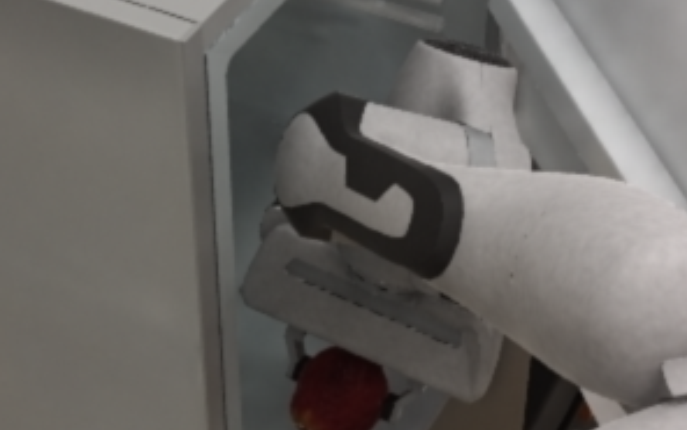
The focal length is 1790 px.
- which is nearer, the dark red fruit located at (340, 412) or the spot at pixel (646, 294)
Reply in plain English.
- Between the dark red fruit located at (340, 412) and the spot at pixel (646, 294), the one closer to the camera is the spot at pixel (646, 294).
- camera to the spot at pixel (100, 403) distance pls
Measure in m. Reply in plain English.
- The distance from the camera to the spot at pixel (100, 403) is 1.30 m.
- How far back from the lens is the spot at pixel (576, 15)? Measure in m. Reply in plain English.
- From the viewpoint of this photo, the spot at pixel (576, 15) is 1.35 m away.
